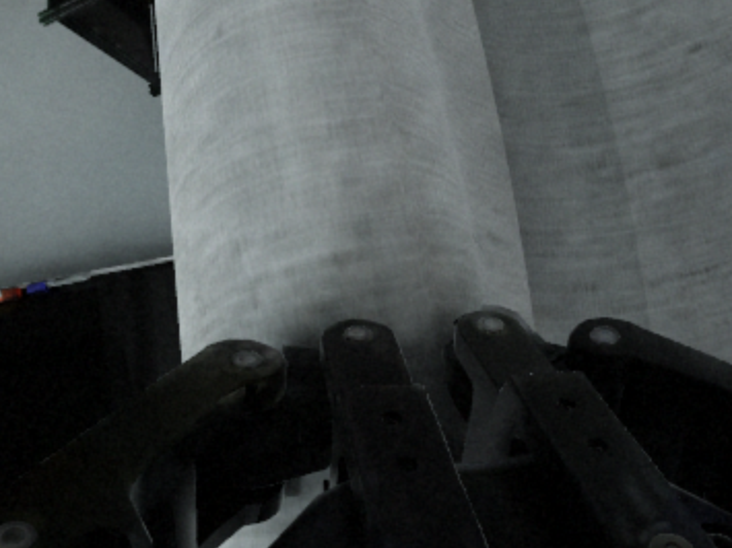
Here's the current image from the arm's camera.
Operator: Along the viewing direction, how far away is pixel (557, 427)? Reply in plain English.
Robot: 9.8 cm.
Operator: Need the farther of pixel (248, 161) and pixel (720, 448) from the camera. Reply in plain English.
Robot: That would be pixel (248, 161).
Operator: Range to pixel (36, 516)? Reply in plain English.
Robot: Roughly 8.3 cm.
Operator: Could you figure out which of pixel (553, 248) and pixel (85, 167) is farther away? Reply in plain English.
Robot: It would be pixel (85, 167).
Operator: Does pixel (52, 406) fall at a range of less than 90 cm from the camera?
Robot: No.
Operator: How much distance lies between pixel (553, 248) and pixel (36, 516), point to point? Reply in plain English.
Robot: About 17.4 cm apart.
